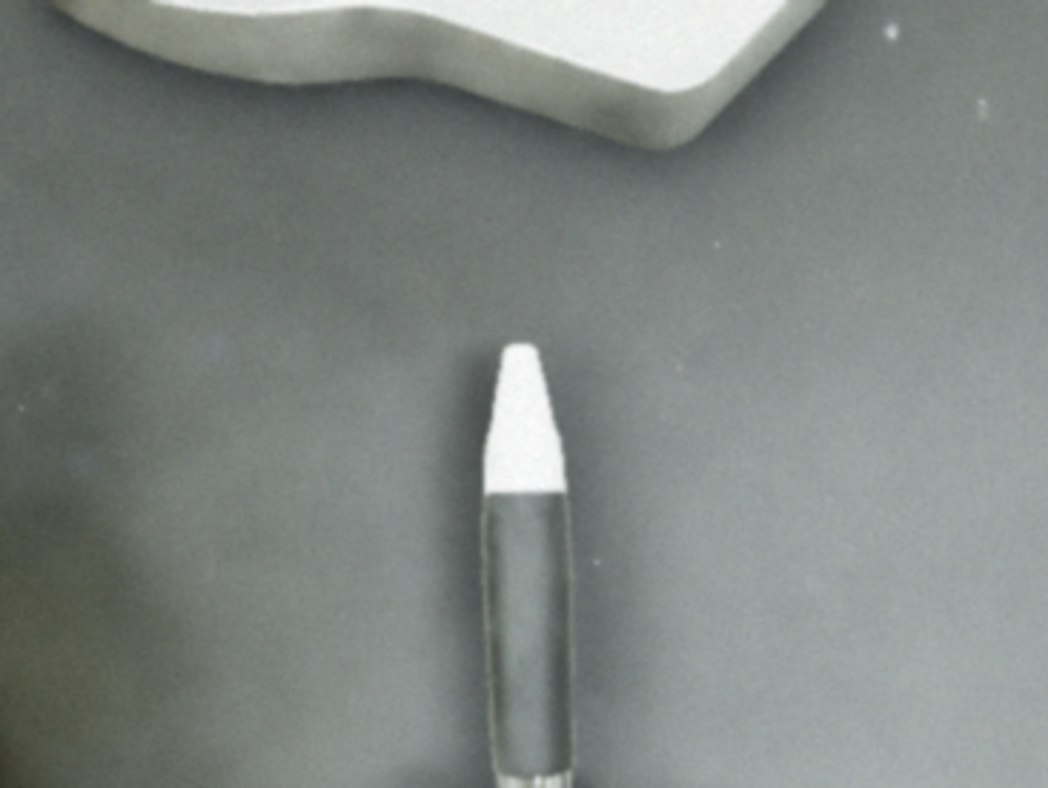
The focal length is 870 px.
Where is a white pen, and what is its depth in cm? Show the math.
Location: (525, 766)
Edge pixels: (492, 761), (575, 760)
Size in pixels = sqrt((575 - 492)^2 + (761 - 760)^2) = 83 px
Actual size ≈ 1.0 cm
Distance = focal length * actual size / size in pixels = 870 * 1.0 / 83 = 10.5 cm
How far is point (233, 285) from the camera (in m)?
0.127
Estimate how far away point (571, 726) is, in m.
0.108
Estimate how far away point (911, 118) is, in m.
0.124
